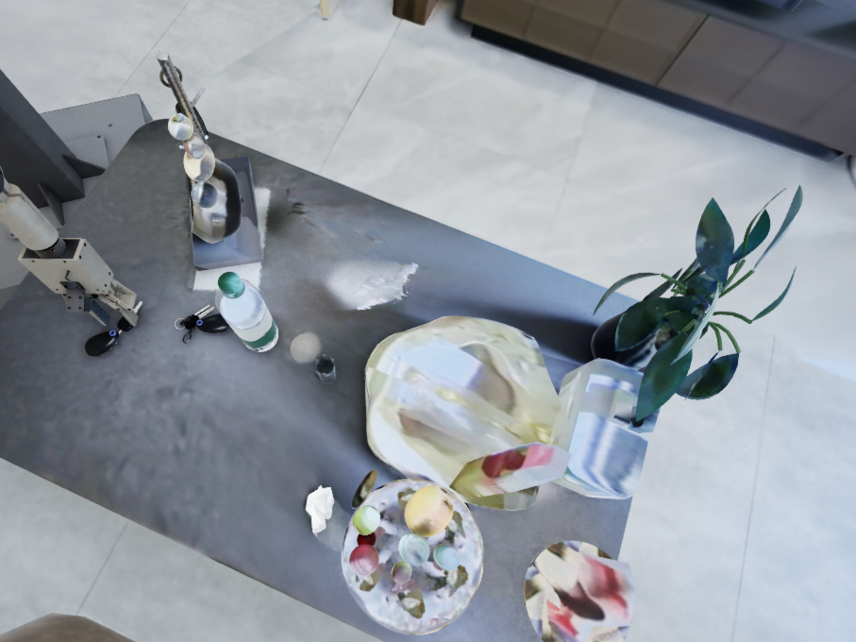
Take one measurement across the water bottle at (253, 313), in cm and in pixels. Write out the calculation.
Actual span ≈ 6.4 cm
Edge pixels: (230, 325), (267, 307)
Span in the image = sqrt((267 - 230)^2 + (325 - 307)^2) = 41 px
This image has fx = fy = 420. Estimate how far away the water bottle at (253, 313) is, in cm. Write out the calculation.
Distance = focal length * actual span / span in the image = 420 * 6.4 / 41 = 65.6 cm
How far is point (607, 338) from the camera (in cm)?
74.0
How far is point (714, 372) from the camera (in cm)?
60.2
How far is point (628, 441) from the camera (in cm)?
63.3
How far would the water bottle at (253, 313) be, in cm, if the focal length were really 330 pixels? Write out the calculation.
Distance = focal length * actual span / span in the image = 330 * 6.4 / 41 = 51.5 cm
